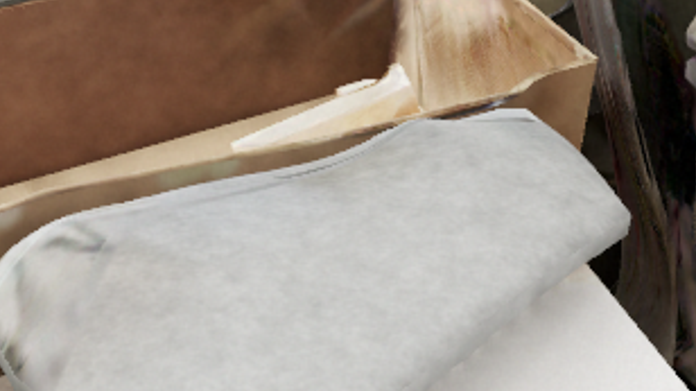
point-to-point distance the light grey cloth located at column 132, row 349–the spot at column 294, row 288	7.9 cm.
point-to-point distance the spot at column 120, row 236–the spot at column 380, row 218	12.4 cm.
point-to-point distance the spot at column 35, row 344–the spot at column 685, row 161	73.5 cm.
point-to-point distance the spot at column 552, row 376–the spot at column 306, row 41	45.1 cm.
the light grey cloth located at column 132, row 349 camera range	86.4 cm.
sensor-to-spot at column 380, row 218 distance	93.5 cm.
